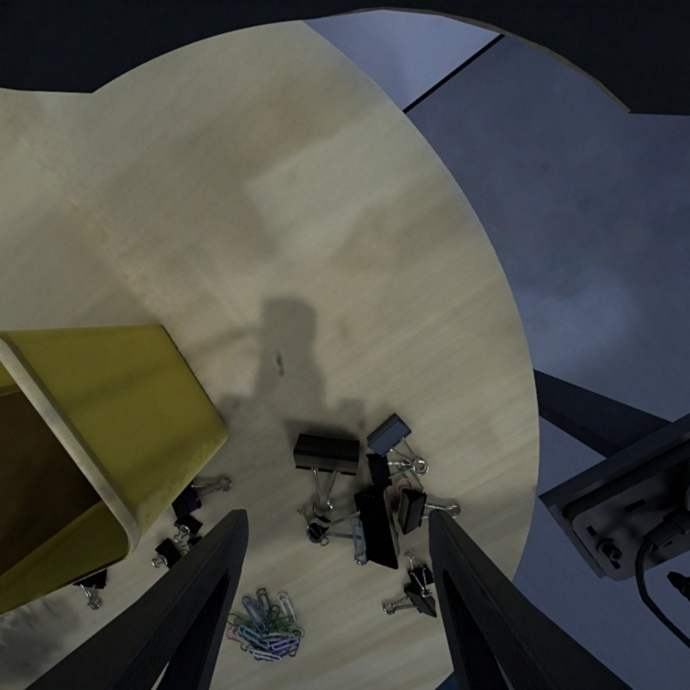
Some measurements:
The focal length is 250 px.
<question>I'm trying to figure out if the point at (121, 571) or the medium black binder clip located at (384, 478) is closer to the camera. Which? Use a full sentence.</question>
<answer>Of the point at (121, 571) and the medium black binder clip located at (384, 478), the shallower in depth is the medium black binder clip located at (384, 478).</answer>
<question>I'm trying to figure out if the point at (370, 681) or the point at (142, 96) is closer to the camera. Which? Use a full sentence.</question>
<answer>Of the point at (370, 681) and the point at (142, 96), the shallower in depth is the point at (142, 96).</answer>
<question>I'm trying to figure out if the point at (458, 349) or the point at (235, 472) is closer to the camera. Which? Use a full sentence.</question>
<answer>Of the point at (458, 349) and the point at (235, 472), the shallower in depth is the point at (458, 349).</answer>
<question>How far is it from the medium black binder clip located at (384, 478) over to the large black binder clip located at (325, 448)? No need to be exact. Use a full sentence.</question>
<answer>The distance separating the medium black binder clip located at (384, 478) and the large black binder clip located at (325, 448) is roughly 0.06m.</answer>
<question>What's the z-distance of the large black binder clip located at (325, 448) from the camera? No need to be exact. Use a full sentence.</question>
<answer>From where the picture was taken, the large black binder clip located at (325, 448) is about 0.20m away.</answer>
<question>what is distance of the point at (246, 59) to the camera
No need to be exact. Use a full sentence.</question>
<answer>From the viewpoint of this photo, the point at (246, 59) is 0.17m away.</answer>
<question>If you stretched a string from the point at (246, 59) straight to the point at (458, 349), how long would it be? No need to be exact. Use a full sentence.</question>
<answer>The Euclidean distance from the point at (246, 59) to the point at (458, 349) measures 0.25m.</answer>
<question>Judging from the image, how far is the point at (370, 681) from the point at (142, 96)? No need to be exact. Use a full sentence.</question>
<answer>The distance from the point at (370, 681) to the point at (142, 96) is 0.55m.</answer>
